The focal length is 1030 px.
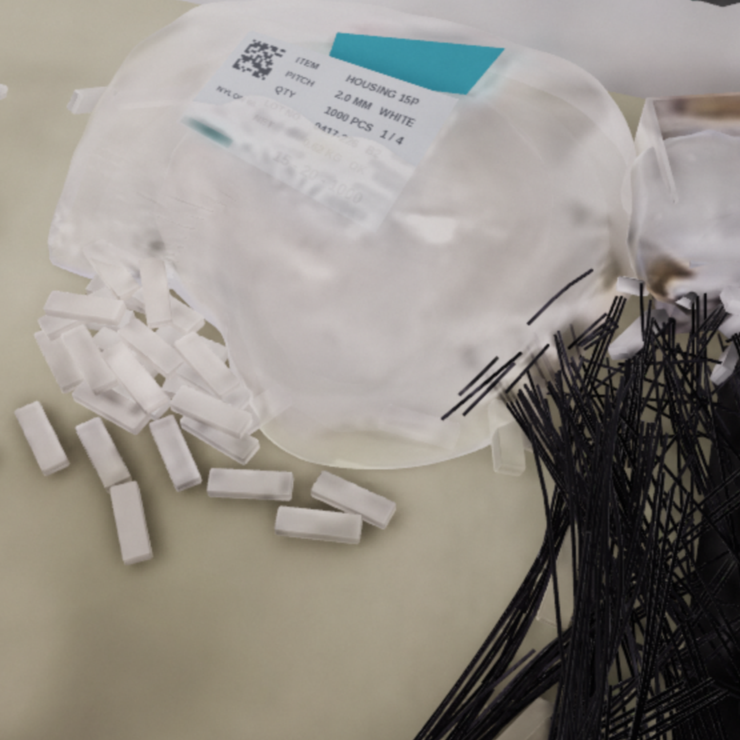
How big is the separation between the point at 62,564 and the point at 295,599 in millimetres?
87

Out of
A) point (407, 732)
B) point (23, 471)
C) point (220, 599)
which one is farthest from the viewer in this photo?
point (23, 471)

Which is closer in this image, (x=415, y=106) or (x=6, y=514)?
(x=6, y=514)

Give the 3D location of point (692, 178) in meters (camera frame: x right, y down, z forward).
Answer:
(0.138, -0.082, 0.435)

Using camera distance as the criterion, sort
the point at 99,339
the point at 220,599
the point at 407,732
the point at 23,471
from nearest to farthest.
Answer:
the point at 407,732 → the point at 220,599 → the point at 23,471 → the point at 99,339

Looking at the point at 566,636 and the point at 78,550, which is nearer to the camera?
the point at 566,636

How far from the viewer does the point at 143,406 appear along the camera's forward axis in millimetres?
409

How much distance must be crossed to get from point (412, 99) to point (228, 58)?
0.085 meters

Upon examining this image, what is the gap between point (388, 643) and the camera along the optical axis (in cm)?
36.6

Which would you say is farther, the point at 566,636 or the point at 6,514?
the point at 6,514

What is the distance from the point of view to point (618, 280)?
0.424 metres

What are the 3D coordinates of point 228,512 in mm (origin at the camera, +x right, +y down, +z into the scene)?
(-54, 55, 397)

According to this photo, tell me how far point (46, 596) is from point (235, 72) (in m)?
0.230

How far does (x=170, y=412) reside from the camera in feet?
1.389

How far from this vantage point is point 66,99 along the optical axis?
0.534 m

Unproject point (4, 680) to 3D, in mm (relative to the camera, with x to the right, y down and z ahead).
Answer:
(-126, 107, 359)

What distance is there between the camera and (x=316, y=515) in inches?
15.35

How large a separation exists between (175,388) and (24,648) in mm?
115

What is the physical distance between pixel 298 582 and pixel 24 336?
16.5cm

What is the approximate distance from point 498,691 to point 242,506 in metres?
0.119

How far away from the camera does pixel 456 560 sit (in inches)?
15.16

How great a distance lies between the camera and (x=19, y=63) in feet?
1.806

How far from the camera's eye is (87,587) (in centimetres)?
37.9
